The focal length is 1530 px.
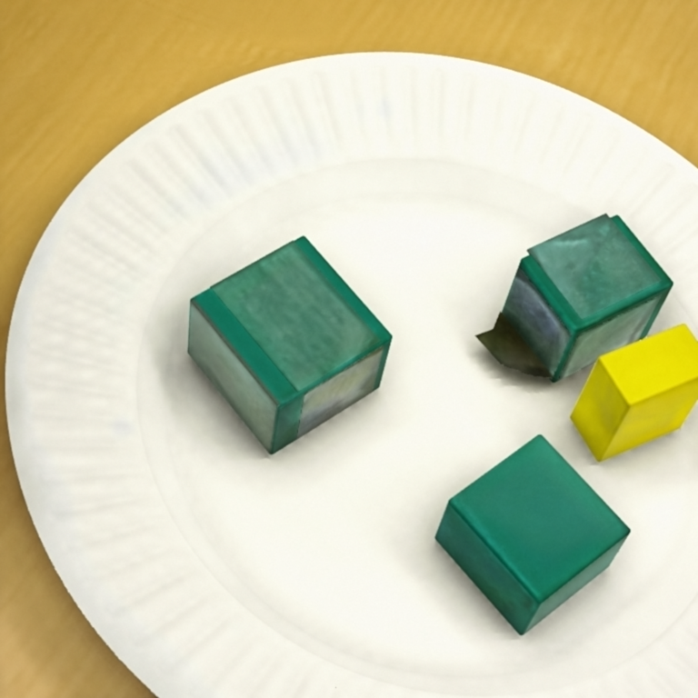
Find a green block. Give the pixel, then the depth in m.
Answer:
[577,289], 0.406 m

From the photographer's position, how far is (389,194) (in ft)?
1.48

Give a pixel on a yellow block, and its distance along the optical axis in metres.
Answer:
[639,394], 0.386 metres

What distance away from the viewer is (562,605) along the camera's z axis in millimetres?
390

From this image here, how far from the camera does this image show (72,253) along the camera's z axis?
0.41 m

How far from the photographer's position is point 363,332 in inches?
15.45

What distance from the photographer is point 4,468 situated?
394 millimetres

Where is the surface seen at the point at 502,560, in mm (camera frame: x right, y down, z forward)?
(37, 51, 369)

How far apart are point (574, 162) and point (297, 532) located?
0.14 metres

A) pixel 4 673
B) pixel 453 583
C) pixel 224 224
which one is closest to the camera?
pixel 4 673

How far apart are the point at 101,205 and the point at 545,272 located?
12.1 centimetres

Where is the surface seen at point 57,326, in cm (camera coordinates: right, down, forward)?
(-7.5, -0.6, 39.5)

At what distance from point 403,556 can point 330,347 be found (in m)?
0.06

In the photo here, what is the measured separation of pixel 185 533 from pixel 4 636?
0.163 feet

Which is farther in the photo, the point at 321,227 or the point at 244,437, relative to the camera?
the point at 321,227

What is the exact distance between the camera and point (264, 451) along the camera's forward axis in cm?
40.3

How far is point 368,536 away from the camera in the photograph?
1.290 feet

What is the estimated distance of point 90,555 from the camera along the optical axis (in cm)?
36.0

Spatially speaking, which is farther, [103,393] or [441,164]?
[441,164]
